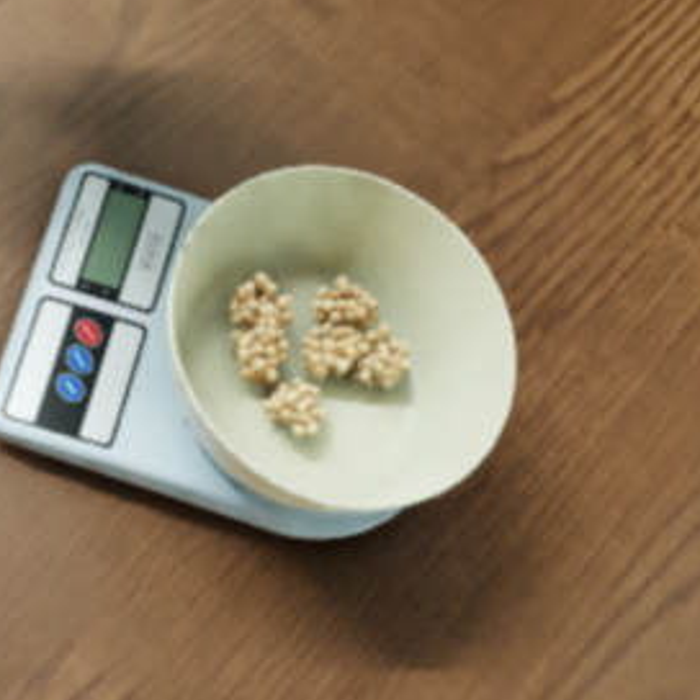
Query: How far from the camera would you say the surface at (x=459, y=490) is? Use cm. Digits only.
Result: 85.3
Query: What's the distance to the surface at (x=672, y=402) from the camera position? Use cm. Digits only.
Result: 92.3
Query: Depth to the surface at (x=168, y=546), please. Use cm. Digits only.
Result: 78.5
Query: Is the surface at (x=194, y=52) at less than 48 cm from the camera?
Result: no
